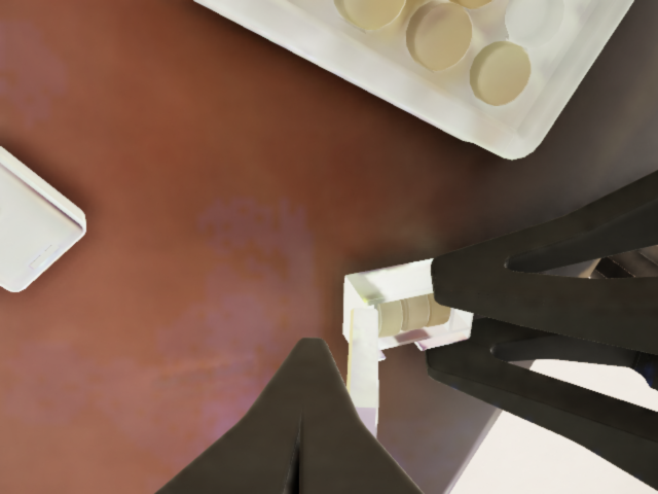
the point at (8, 177) camera distance: 4.2 inches
the point at (655, 211) depth: 5.7 inches
viewer distance to the point at (515, 126): 5.0 inches
the point at (392, 297) distance from viewpoint: 5.4 inches
the point at (556, 96) z distance from camera: 4.8 inches
the point at (553, 356) camera depth: 6.2 inches
range to the point at (582, 252): 5.7 inches
